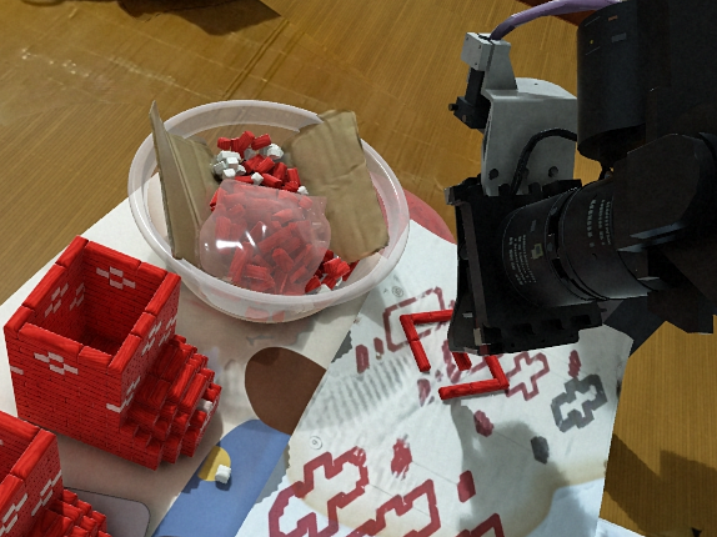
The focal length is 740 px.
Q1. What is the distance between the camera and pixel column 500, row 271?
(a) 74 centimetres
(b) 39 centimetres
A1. (b) 39 centimetres

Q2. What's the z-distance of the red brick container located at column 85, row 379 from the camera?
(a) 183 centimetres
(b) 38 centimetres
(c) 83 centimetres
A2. (b) 38 centimetres

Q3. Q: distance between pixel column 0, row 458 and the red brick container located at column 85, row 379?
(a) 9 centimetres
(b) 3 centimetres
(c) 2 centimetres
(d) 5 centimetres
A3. (d) 5 centimetres

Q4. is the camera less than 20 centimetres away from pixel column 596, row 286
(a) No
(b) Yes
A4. (a) No

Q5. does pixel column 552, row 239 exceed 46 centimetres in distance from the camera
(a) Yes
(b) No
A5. (b) No

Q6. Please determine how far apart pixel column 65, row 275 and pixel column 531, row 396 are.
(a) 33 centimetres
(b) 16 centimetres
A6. (a) 33 centimetres

